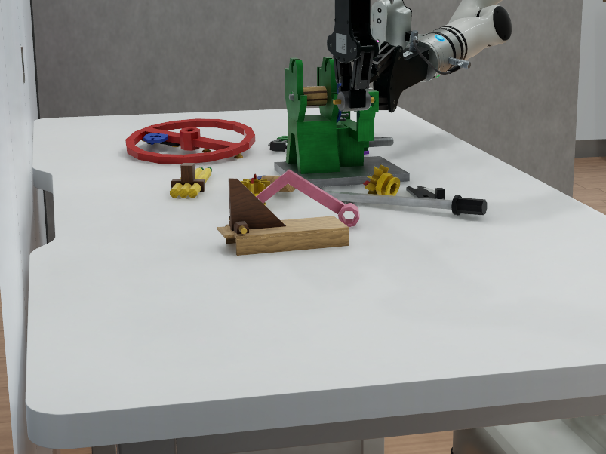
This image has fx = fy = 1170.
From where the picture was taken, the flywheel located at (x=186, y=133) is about 1.59 meters away.
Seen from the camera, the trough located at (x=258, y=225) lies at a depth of 1.13 meters.
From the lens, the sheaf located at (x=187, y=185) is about 1.36 meters away.
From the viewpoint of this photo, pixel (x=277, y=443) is 0.85 meters away.
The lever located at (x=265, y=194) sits 1.22 meters from the camera.
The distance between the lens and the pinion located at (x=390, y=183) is 1.32 meters.
